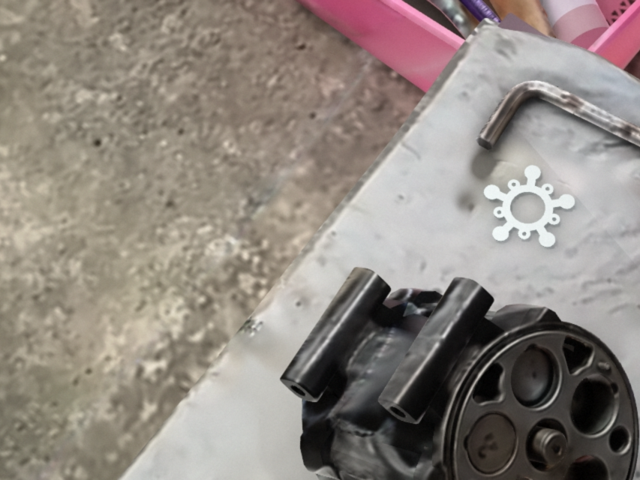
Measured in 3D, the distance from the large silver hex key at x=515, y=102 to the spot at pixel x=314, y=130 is thirty-one centimetres.
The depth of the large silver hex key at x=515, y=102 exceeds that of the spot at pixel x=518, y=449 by twenty-six centimetres.
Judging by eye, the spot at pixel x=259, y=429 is one hundred forty-nine centimetres from the camera.
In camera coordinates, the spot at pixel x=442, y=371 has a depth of one hundred twenty-eight centimetres.
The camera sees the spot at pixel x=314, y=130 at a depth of one hundred eighty-four centimetres.
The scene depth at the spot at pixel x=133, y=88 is one hundred eighty-six centimetres.
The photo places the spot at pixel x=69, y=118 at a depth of one hundred eighty-five centimetres.
